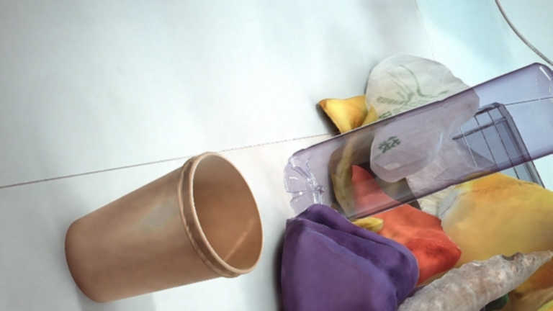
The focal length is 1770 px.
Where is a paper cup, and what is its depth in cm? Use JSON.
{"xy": [209, 193], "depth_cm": 103.7}
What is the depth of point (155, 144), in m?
1.147
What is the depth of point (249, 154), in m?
1.247
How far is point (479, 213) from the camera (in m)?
1.280
